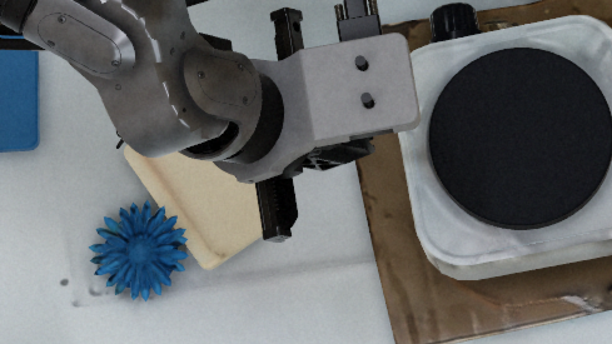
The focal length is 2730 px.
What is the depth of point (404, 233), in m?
1.588
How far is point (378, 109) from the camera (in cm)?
138.8
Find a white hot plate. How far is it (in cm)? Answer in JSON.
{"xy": [561, 146], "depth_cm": 153.4}
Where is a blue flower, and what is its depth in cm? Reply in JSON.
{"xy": [134, 257], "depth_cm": 158.5}
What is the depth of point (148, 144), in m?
1.356
